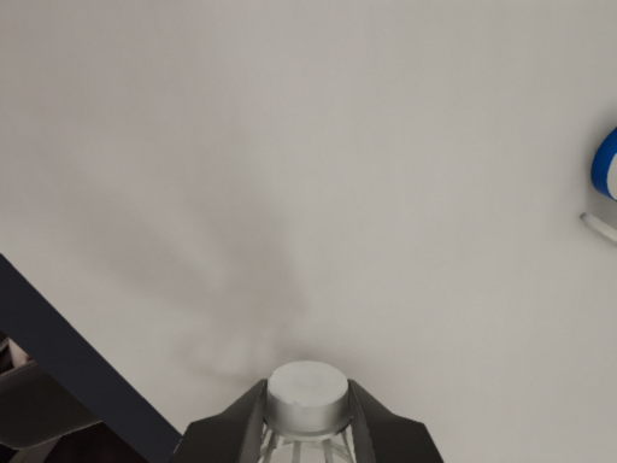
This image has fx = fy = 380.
Operator: How far off is point (323, 210) from whoever took this picture, in centimeters?
Robot: I'd say 11.0 cm.
Operator: Along the viewing direction, how far away is point (145, 211), in centimeters?
Robot: Close to 10.3 cm.
Operator: Distance of point (41, 115) from the lens, in centimeters?
Robot: It's roughly 8.8 cm from the lens.
Operator: how far point (362, 414) from point (612, 443)
Give it in centimeters.
Robot: Roughly 19.7 cm.
Operator: How far is point (362, 414) from me, looking through this camera, in centimeters?
Robot: Roughly 8.2 cm from the viewpoint.
